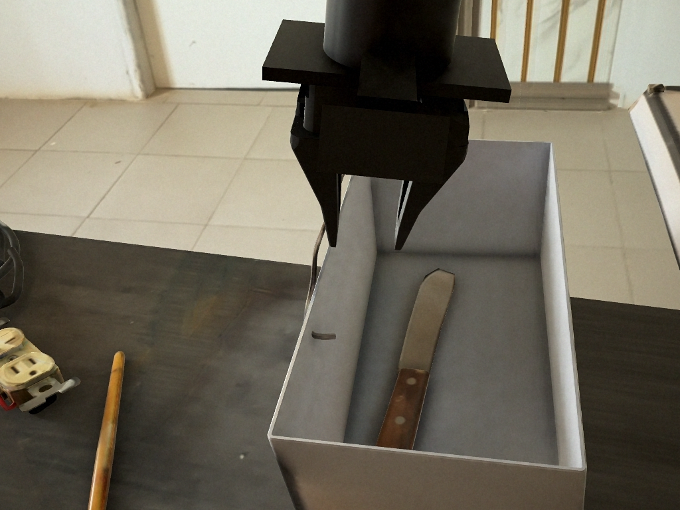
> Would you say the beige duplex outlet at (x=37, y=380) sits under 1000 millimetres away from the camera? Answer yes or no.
yes
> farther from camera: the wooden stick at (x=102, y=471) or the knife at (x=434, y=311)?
the knife
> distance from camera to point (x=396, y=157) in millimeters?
242 millimetres
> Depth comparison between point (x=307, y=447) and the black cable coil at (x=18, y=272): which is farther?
the black cable coil at (x=18, y=272)
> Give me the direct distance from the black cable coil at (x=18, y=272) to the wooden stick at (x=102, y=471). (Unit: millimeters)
236 millimetres
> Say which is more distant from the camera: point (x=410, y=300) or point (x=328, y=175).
point (x=410, y=300)
